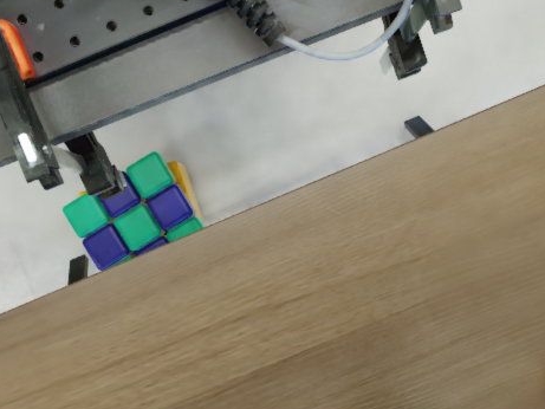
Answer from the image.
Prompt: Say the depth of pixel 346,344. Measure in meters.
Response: Around 0.424m.

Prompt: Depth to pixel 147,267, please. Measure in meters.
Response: I'd estimate 0.426m.

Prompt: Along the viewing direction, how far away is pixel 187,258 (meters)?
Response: The depth is 0.426m.

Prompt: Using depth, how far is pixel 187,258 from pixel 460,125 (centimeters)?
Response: roughly 21.3cm

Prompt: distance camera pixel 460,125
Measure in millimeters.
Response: Its depth is about 426mm.

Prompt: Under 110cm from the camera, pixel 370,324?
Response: yes

